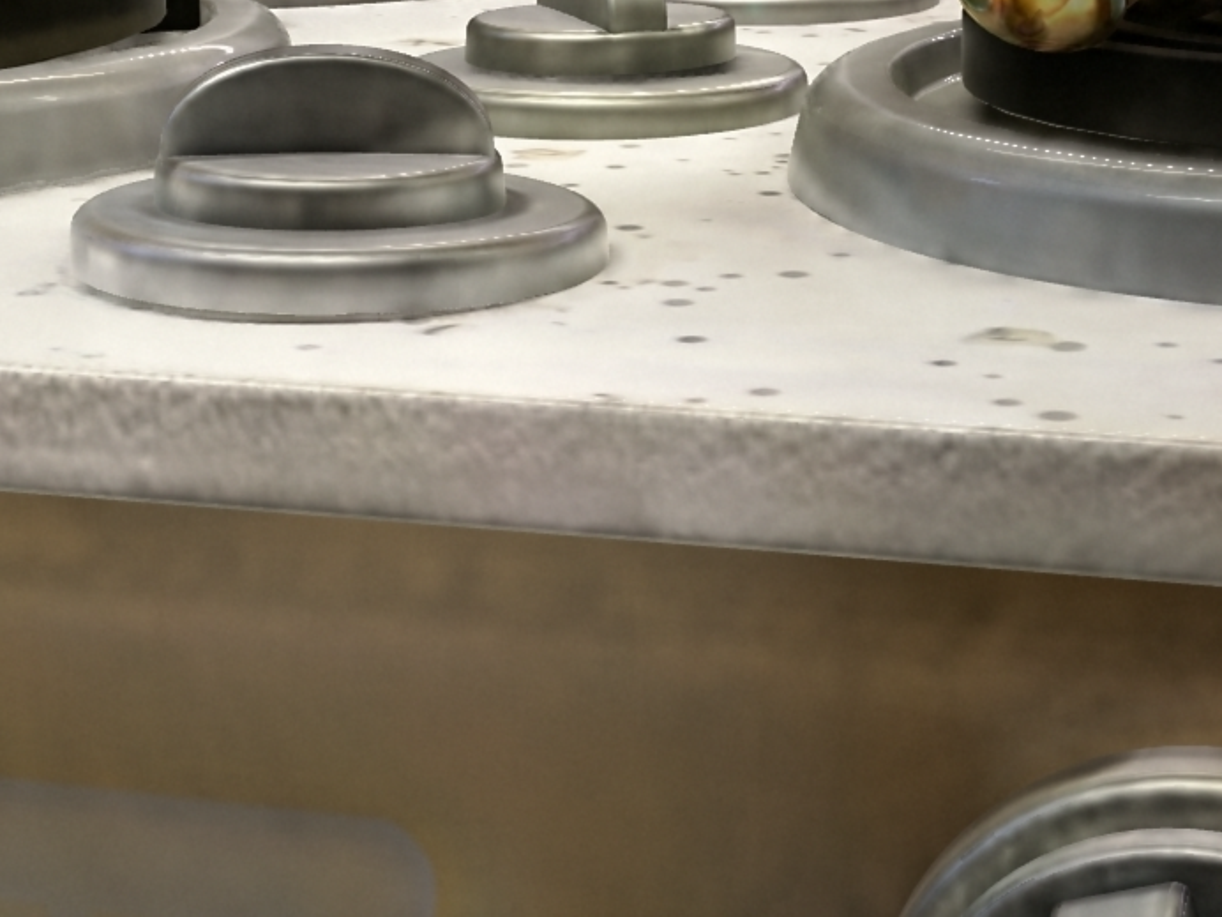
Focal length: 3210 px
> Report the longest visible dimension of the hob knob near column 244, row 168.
33 mm.
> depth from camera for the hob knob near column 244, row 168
311 mm.
